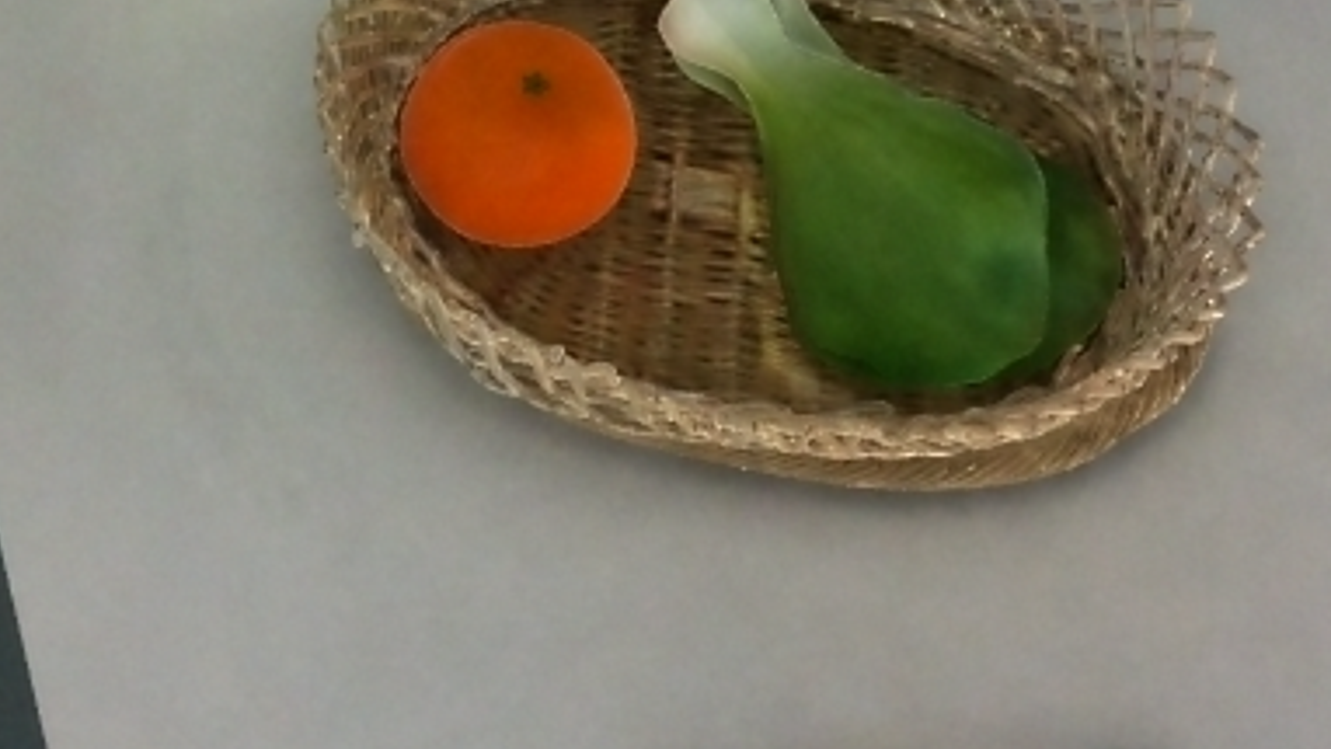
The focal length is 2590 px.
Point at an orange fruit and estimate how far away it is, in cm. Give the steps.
Pixel: (489, 158)
Edge pixels: (401, 134), (633, 134)
Size in the image = 633 − 401 = 232 px
Physical size ≈ 7.6 cm
Depth = focal length × physical size / size in the image = 2590 × 7.6 / 232 = 84.8 cm
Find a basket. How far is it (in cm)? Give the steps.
Pixel: (684, 304)
Edge pixels: (320, 50), (1239, 254)
Size in the image = √((1239 − 320)² + (254 − 50)²) = 941 px
Physical size ≈ 30.9 cm
Depth = focal length × physical size / size in the image = 2590 × 30.9 / 941 = 85.0 cm
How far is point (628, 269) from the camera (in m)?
0.88
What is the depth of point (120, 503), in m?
0.83
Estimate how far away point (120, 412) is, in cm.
84.8
